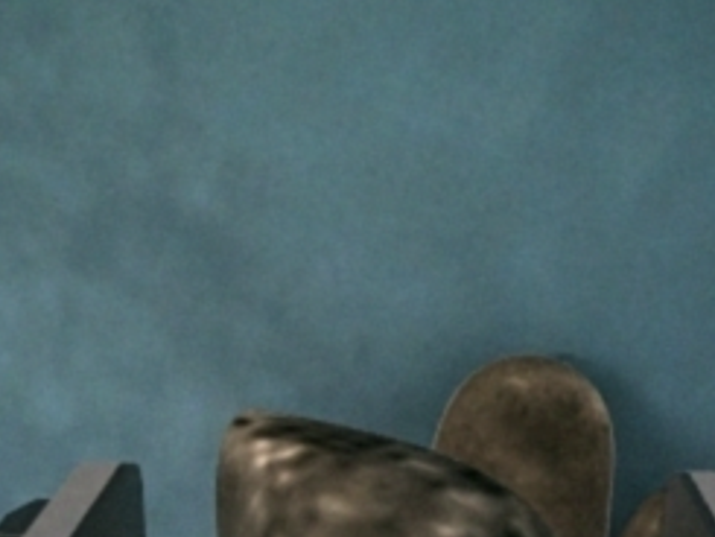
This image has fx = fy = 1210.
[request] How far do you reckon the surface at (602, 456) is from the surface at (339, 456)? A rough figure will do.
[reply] 2 in
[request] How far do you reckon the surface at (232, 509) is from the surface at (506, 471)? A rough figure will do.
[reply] 2 in
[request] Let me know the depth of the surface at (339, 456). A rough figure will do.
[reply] 6 in
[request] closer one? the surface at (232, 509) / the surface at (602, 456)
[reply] the surface at (232, 509)
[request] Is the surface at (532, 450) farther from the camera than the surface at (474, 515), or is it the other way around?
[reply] the surface at (532, 450)
